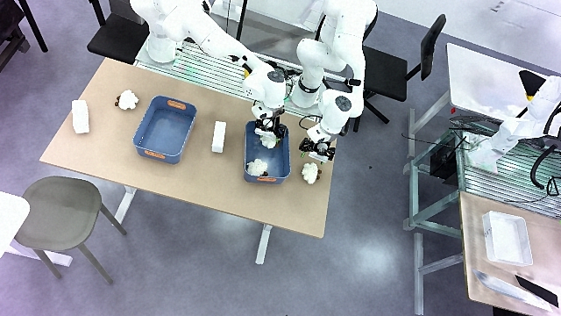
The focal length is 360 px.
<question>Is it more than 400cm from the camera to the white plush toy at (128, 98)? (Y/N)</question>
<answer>N</answer>
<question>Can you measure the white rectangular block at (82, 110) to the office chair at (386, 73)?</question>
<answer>213cm</answer>
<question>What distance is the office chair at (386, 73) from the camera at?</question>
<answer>277cm</answer>
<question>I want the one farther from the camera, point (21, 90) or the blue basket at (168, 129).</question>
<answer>point (21, 90)</answer>
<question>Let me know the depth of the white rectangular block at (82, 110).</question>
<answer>148cm</answer>
